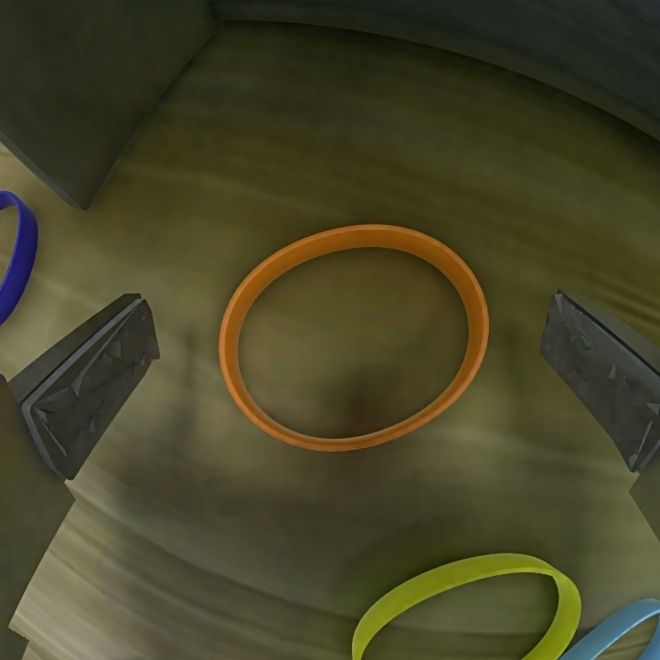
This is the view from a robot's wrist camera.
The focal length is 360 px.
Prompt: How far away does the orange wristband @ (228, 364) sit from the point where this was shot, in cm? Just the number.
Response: 9.0

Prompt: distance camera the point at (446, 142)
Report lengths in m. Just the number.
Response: 0.113

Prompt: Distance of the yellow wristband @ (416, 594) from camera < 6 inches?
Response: yep

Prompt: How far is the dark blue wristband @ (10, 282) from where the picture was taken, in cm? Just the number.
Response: 9.9

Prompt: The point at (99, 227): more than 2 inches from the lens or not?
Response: yep

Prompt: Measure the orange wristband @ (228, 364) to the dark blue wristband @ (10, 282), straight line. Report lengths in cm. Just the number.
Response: 9.9

